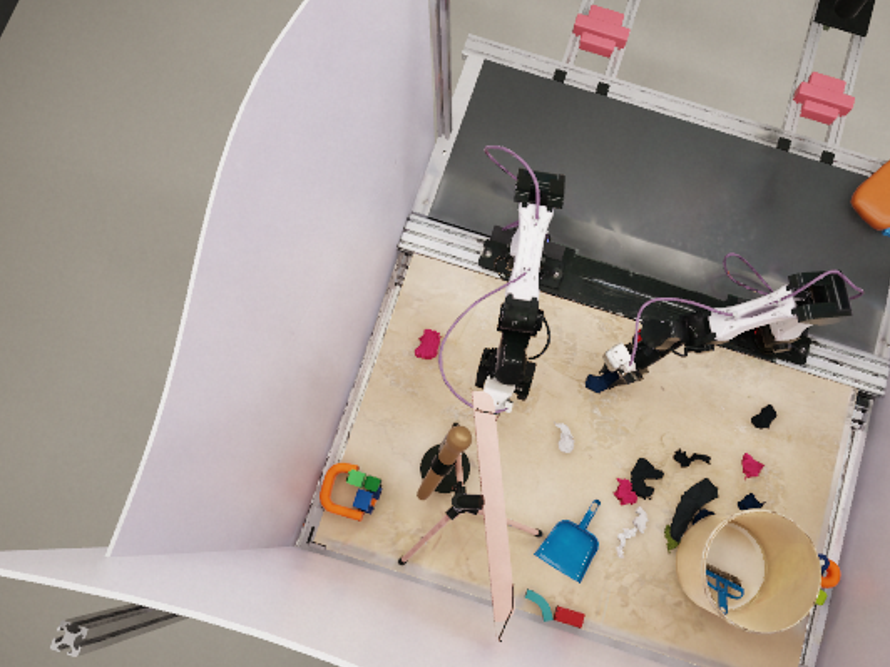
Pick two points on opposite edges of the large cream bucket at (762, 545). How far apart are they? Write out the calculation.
True size ≈ 29.0 cm
Edges: (689, 529), (814, 604)
Apparent size = √((814 - 689)² + (604 - 529)²) = 146 px
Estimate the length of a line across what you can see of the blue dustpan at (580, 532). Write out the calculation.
True size ≈ 17.7 cm
Edges: (556, 569), (600, 503)
Apparent size = √((600 - 556)² + (569 - 503)²) = 79 px
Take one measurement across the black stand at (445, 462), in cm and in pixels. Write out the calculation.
True size ≈ 11.0 cm
Edges: (421, 461), (470, 464)
Apparent size = √((470 - 421)² + (464 - 461)²) = 49 px
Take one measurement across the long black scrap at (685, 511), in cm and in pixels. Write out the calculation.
True size ≈ 14.3 cm
Edges: (671, 529), (711, 483)
Apparent size = √((711 - 671)² + (529 - 483)²) = 61 px
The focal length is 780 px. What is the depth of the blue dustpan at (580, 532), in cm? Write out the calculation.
Depth = focal length × true size / apparent size = 780 × 17.7 / 79 = 174.8 cm
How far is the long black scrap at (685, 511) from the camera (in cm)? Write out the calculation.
Depth = focal length × true size / apparent size = 780 × 14.3 / 61 = 182.9 cm
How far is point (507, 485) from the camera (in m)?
1.77
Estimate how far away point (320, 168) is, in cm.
120.0
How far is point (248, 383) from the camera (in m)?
1.13
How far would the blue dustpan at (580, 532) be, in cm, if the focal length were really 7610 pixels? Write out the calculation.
Depth = focal length × true size / apparent size = 7610 × 17.7 / 79 = 1705.0 cm
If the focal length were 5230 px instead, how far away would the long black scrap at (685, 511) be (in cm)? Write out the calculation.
Depth = focal length × true size / apparent size = 5230 × 14.3 / 61 = 1226.0 cm
